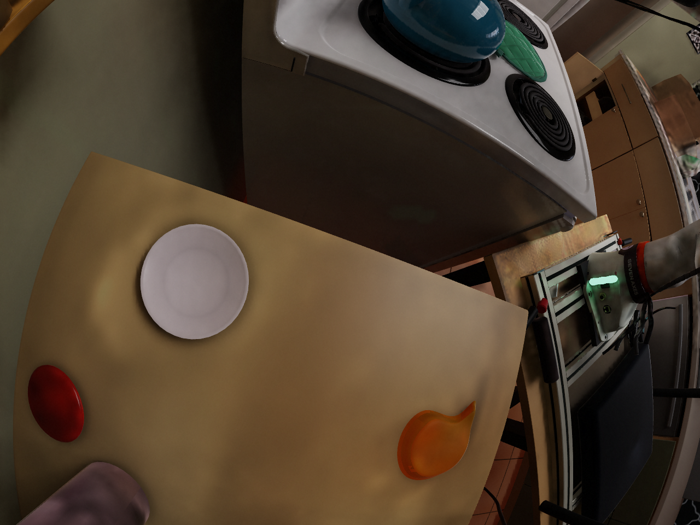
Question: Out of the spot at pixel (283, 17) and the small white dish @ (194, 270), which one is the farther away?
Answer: Of the pair the spot at pixel (283, 17) and the small white dish @ (194, 270), the one farther out is the spot at pixel (283, 17).

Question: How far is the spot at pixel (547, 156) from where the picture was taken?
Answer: Along the camera's viewing axis, the spot at pixel (547, 156) is 41 centimeters out.

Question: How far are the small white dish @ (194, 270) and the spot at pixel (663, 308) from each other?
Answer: The spot at pixel (663, 308) lies at a distance from the small white dish @ (194, 270) of about 92 centimeters.

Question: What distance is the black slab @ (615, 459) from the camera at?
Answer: The camera's distance to the black slab @ (615, 459) comes out to 44 centimeters.

